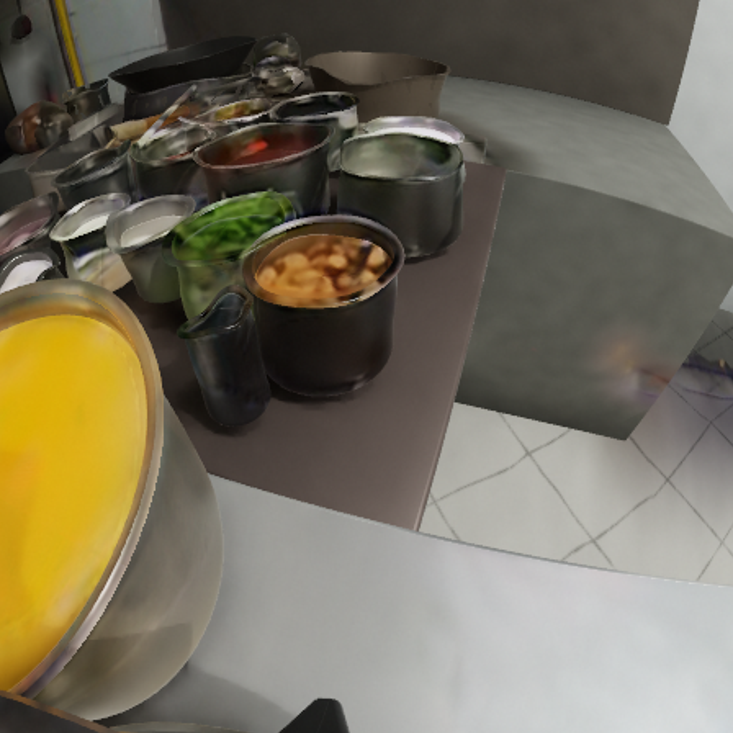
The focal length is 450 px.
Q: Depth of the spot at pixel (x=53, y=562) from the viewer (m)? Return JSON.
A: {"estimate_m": 0.109}
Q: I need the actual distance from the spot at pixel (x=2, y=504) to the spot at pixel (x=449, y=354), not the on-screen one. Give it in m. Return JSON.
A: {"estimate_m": 0.396}
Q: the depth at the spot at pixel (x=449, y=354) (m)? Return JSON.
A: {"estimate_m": 0.449}
